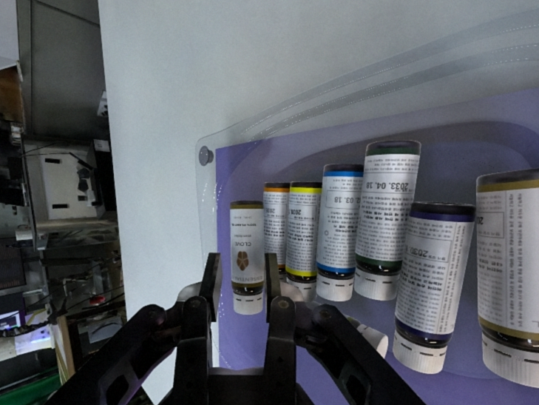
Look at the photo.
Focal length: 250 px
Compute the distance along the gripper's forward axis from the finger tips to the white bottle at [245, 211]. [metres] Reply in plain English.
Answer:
I'd say 0.019 m.
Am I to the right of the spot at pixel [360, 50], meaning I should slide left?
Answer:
no
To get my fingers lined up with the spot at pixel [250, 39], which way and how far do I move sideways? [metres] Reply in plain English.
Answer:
That's 0.005 m right.
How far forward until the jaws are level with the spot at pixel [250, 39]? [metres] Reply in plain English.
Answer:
That'd be 0.132 m.
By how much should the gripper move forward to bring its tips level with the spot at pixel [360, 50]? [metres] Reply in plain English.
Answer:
The spot at pixel [360, 50] is 0.052 m ahead.
